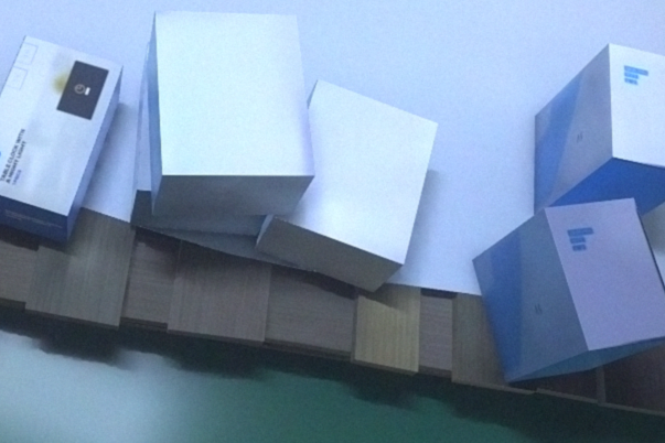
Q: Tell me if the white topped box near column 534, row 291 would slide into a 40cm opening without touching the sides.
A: yes
